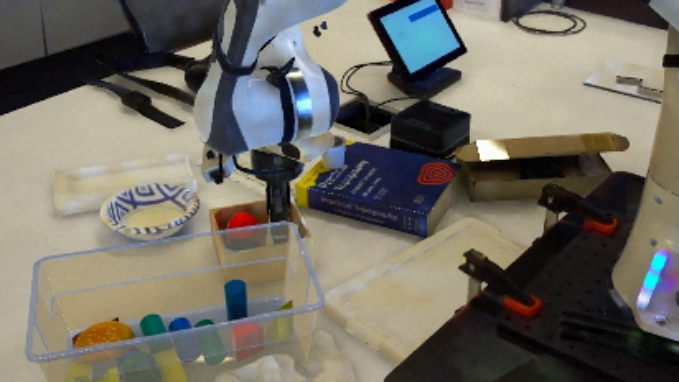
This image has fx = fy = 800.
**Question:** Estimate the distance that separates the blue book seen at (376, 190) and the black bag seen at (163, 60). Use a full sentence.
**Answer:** The distance of the blue book seen at (376, 190) from the black bag seen at (163, 60) is about 0.81m.

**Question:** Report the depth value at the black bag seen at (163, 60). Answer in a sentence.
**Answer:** The distance between the camera and the black bag seen at (163, 60) comes out to 1.92m.

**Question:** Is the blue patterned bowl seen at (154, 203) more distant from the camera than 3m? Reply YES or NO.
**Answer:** NO

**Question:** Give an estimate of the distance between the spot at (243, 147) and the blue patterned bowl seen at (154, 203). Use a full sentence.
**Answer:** In the real scene, the spot at (243, 147) and the blue patterned bowl seen at (154, 203) are separated by 0.44m, point to point.

